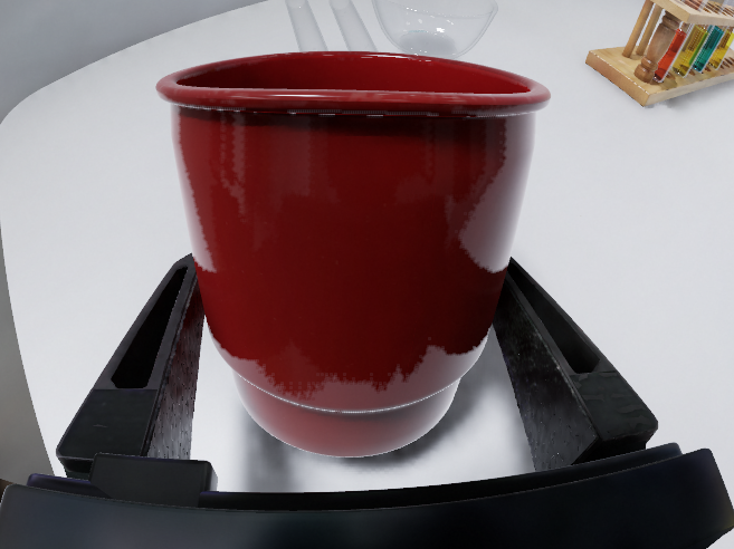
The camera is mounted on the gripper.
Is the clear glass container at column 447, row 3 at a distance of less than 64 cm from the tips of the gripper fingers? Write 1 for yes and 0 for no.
1
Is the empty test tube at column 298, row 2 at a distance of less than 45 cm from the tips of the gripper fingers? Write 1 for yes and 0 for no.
1
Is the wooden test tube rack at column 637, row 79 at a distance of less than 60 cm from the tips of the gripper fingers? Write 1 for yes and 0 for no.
1
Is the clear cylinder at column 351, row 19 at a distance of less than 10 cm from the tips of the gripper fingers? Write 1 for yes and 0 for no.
0
